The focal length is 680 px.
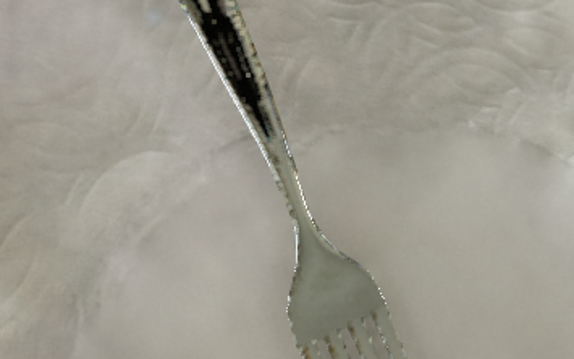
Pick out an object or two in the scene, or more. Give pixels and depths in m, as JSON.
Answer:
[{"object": "silver fork", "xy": [322, 296], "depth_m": 0.165}]

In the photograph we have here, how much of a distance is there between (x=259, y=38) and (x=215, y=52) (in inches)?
2.71

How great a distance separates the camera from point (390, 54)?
23.1cm

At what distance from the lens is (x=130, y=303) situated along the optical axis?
0.20 m

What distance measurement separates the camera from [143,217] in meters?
0.21

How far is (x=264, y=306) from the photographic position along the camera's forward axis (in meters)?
0.21

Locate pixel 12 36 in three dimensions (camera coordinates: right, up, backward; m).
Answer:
(-0.085, 0.044, -0.214)

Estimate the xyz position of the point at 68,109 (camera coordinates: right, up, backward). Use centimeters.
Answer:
(-6.7, 2.2, -21.2)

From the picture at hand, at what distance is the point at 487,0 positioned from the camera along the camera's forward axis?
9.45 inches

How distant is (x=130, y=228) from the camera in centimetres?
20.8

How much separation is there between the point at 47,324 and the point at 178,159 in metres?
0.06

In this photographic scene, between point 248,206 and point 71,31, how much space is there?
7.8 cm

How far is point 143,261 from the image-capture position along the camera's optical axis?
0.678 feet

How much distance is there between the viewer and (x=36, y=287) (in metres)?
0.20
